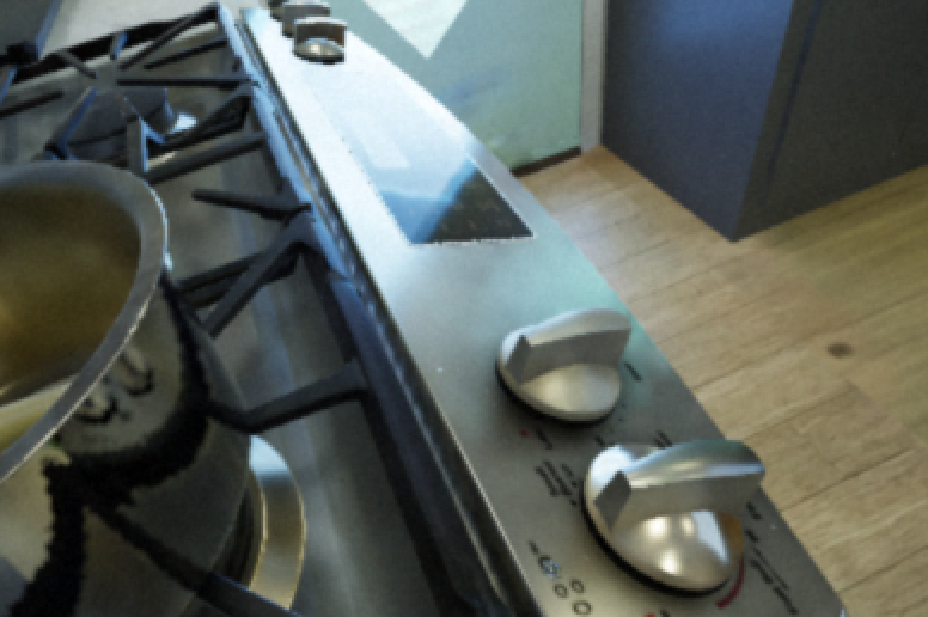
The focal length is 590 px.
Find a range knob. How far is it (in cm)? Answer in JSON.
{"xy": [678, 541], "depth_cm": 18.7}
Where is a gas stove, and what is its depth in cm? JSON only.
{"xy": [460, 615], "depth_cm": 17.8}
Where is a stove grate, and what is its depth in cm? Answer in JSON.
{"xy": [154, 29], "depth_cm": 69.2}
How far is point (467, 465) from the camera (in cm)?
22.0
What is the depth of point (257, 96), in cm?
47.8
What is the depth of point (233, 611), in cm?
18.6
